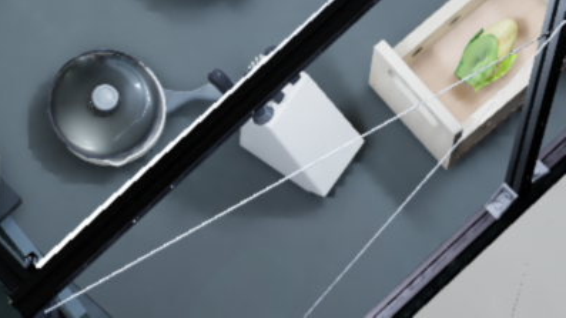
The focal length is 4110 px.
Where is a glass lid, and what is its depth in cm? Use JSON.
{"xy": [113, 86], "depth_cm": 424.0}
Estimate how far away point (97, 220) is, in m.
2.916
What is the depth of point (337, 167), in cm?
421.5
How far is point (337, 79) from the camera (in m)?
4.280
